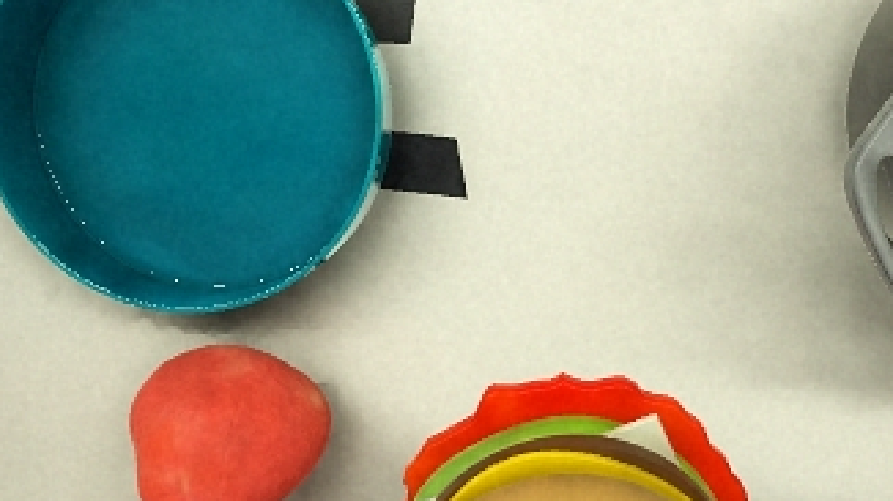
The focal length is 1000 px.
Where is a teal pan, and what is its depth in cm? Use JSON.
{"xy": [247, 132], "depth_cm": 30.1}
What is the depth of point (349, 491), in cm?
31.7
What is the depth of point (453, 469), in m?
0.202
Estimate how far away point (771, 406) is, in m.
0.310
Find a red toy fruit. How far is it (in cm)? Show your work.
Position in the image: (215, 447)
Edge pixels: (131, 440), (328, 440)
Span in pixels = 328 - 131 = 197 px
True span: about 5.2 cm
Distance = focal length * true span / span in pixels = 1000 * 5.2 / 197 = 26.4 cm
